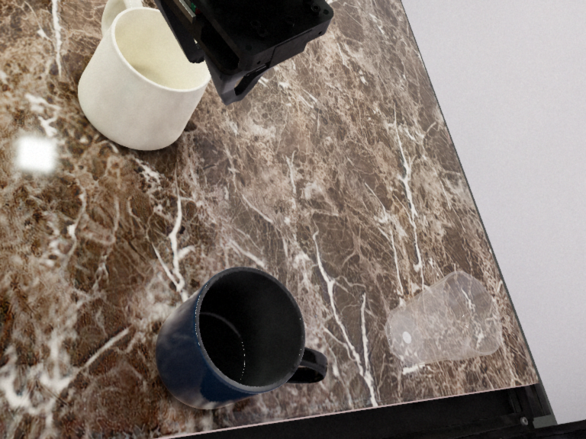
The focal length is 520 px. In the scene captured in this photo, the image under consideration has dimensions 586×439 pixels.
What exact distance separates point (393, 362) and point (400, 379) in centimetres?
1.8

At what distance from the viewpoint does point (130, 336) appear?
15.54 inches

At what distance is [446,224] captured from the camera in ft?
2.331

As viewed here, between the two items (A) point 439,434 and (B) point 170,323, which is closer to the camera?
(B) point 170,323

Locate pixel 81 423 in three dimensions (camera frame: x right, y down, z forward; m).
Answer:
(-0.144, 0.138, 0.350)

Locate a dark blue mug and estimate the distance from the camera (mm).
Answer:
(215, 363), 415 mm

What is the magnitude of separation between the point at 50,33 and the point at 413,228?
461 millimetres

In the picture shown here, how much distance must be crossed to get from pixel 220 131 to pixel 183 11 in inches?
10.62

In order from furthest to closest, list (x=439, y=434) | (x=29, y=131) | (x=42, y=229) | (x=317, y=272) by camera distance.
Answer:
(x=439, y=434), (x=317, y=272), (x=29, y=131), (x=42, y=229)

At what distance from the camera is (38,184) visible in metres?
0.408

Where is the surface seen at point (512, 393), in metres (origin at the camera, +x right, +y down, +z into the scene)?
(0.299, 0.238, 0.703)

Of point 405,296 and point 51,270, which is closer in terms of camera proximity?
point 51,270

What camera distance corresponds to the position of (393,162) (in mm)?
705

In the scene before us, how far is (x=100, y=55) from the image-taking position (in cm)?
42.2

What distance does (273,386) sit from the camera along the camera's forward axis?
34.7 centimetres

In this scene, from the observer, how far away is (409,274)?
61.7 cm

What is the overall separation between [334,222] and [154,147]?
0.217 meters

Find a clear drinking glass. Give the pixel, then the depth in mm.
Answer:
[441, 327], 478 mm

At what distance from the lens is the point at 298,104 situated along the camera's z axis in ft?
2.116
